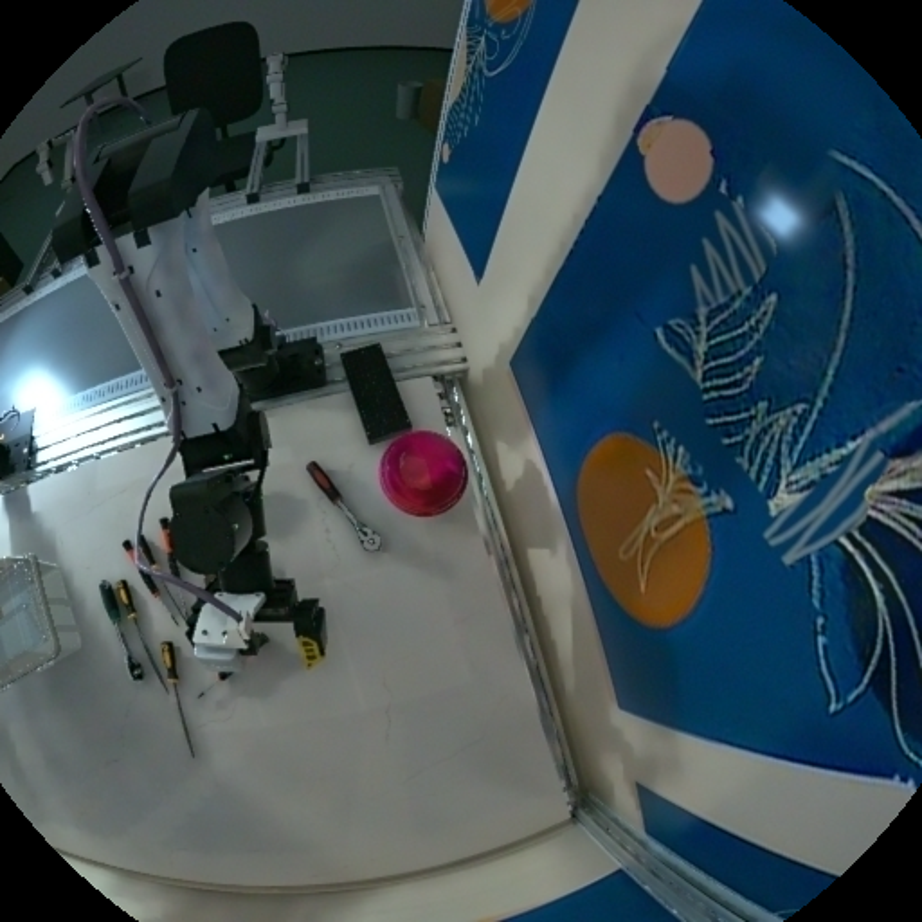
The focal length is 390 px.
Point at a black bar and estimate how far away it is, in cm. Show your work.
Pixel: (375, 370)
Endpoints: (353, 400), (396, 386)
Size in pixels = √((396 − 353)² + (400 − 386)²) = 45 px
True size ≈ 6.3 cm
Depth = focal length × true size ÷ size in pixels = 390 × 6.3 ÷ 45 = 54.6 cm
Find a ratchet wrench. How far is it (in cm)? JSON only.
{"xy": [132, 668], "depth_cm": 33.6}
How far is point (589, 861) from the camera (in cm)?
29.2
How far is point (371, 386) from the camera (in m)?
0.529
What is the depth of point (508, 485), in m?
0.538
